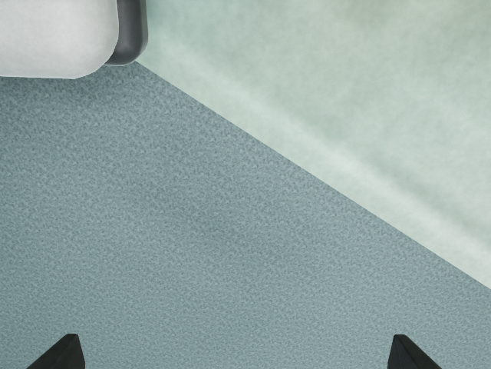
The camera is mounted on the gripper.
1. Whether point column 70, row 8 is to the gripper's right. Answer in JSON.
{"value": false}
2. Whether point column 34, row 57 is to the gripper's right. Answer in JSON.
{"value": false}
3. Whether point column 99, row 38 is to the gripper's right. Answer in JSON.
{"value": false}
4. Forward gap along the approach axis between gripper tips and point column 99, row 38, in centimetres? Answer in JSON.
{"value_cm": 26.8}
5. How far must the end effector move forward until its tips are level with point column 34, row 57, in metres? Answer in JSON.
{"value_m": 0.252}
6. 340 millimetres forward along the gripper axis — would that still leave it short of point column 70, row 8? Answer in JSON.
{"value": false}
